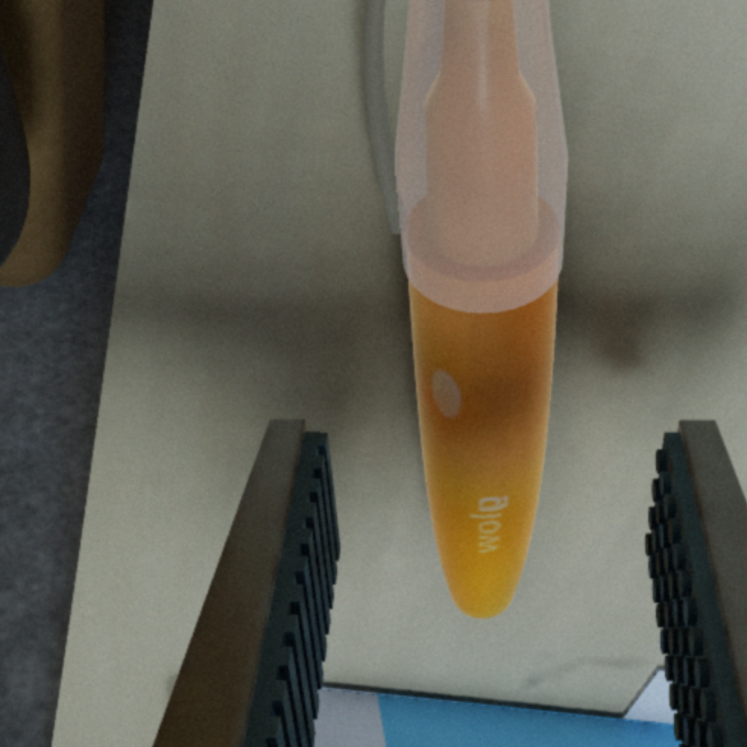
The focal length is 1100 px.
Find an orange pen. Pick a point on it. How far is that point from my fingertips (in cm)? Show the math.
Where the fingertips would meet: at (491, 491), depth ≈ 15.0 cm
Orange pen: at (466, 457), depth ≈ 16.4 cm
Ahead = object depth − fingertip depth = 16.4 − 15.0 = 1.4 cm
Right of the fingertips ≈ -0.4 cm
Down from the fingertips ≈ -0.3 cm
Straight-line distance = √(ahead² + right² + down²) = √(1.4² + (-0.4)² + (-0.3)²) = 1.5 cm
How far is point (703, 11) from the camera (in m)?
0.13
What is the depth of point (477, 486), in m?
0.17
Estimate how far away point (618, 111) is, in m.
0.14
